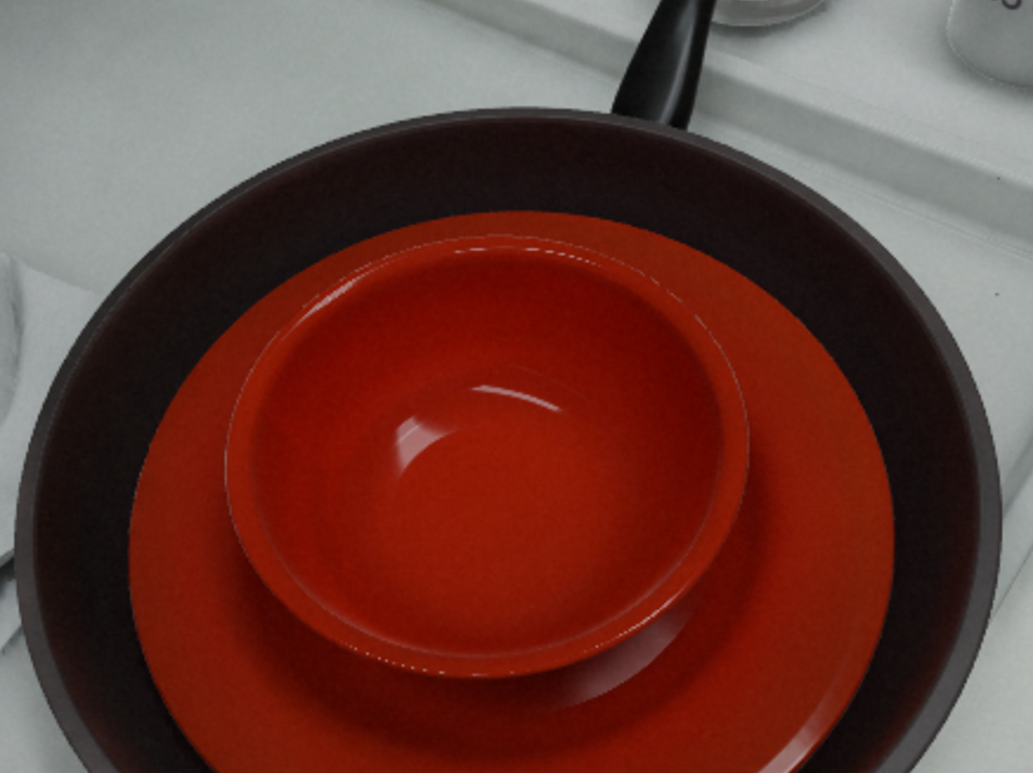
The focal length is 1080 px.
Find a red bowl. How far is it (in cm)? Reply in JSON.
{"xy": [452, 440], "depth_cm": 40.3}
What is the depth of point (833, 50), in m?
0.531
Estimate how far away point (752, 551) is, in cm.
36.2
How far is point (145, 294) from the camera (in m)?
0.413
